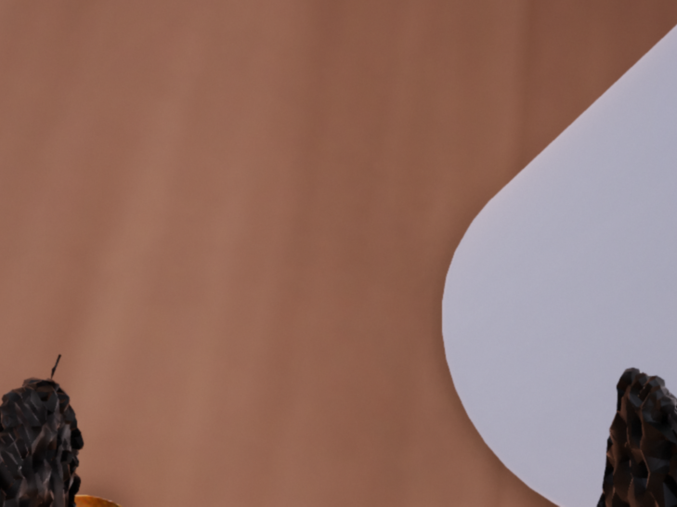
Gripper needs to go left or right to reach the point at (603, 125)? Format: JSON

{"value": "right"}

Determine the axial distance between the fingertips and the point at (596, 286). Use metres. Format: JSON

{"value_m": 0.053}

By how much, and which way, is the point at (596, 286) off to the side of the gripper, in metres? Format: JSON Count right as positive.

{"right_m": 0.048}

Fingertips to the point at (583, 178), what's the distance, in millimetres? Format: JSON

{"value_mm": 87}

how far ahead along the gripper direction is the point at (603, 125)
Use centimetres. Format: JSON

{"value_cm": 7.6}

